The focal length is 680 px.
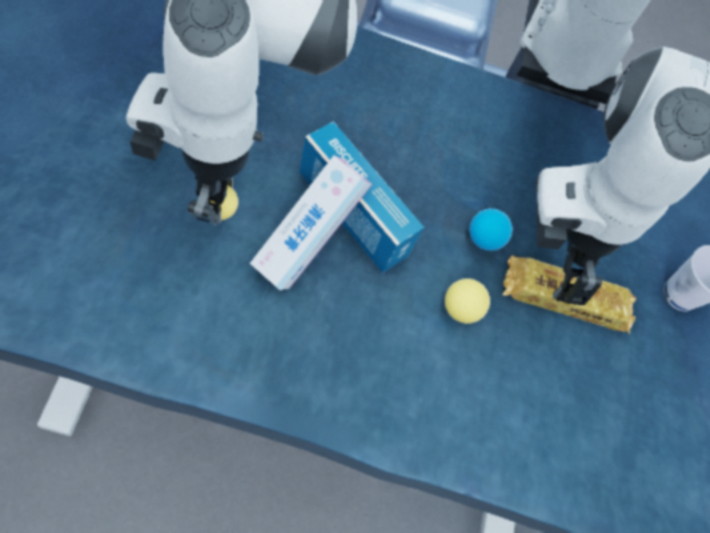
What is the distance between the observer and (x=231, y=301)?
92.1cm

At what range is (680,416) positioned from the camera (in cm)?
96.3

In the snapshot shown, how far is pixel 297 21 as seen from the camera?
66.0 cm

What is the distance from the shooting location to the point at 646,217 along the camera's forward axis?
0.700 meters

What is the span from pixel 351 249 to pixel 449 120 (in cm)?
29.8

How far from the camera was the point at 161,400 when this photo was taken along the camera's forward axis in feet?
2.819

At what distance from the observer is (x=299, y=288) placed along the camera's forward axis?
94.6 centimetres

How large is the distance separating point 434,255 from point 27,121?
613 mm

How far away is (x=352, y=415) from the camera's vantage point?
88.4 centimetres

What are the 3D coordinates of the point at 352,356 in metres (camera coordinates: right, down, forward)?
(-0.003, 0.121, 0.918)

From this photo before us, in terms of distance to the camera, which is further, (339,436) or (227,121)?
(339,436)

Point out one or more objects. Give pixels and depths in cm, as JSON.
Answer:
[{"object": "yellow ball", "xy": [462, 297], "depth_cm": 91.9}, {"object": "blue ball", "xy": [482, 224], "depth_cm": 97.9}]

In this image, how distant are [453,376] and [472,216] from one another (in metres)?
0.258

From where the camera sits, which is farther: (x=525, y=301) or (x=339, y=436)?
(x=525, y=301)

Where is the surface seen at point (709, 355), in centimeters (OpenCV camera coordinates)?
(53.2, 13.3, 101.3)

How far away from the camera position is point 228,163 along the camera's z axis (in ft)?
2.459

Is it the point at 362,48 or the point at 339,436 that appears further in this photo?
the point at 362,48

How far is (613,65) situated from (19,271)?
38.50 inches
